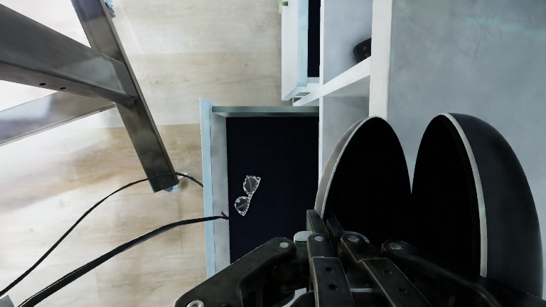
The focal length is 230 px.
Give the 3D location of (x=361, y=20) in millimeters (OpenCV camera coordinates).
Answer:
(152, -227, 399)

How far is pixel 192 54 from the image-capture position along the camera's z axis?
76.4 centimetres

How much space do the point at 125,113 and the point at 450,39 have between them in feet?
2.341

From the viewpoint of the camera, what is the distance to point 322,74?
0.406m

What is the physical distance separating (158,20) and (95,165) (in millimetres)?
520

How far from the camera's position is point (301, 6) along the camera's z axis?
425mm

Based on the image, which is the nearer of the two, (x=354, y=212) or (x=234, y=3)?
(x=354, y=212)

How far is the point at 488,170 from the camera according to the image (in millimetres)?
96

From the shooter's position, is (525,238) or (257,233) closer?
(525,238)

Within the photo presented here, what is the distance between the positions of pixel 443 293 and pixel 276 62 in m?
0.788

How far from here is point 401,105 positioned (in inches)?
8.26

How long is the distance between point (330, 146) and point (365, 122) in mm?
285

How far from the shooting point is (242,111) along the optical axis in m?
0.446

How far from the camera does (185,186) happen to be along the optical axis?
0.810 metres

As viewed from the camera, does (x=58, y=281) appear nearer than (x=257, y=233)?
Yes

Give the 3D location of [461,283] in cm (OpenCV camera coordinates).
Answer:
(7.1, 4.9, 8.7)

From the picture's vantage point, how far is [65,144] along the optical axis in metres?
0.763
